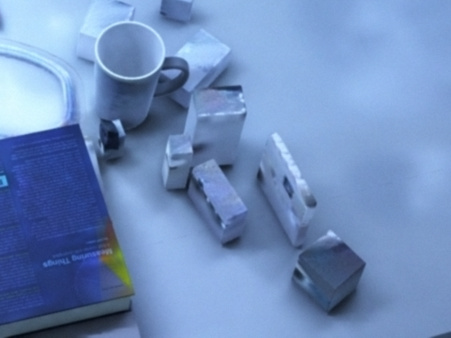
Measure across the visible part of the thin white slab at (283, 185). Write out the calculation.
Actual size ≈ 11.0 cm
Edge pixels: (264, 149), (307, 229)
Size in the image = √((307 - 264)² + (229 - 149)²) = 91 px
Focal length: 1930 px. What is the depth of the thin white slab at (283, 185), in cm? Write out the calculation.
Depth = focal length × actual size / size in the image = 1930 × 11.0 / 91 = 233.3 cm
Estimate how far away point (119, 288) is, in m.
2.228
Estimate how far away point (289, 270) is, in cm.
233.9
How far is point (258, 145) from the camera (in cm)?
244.0
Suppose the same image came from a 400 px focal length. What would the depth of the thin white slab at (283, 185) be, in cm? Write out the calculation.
Depth = focal length × actual size / size in the image = 400 × 11.0 / 91 = 48.4 cm
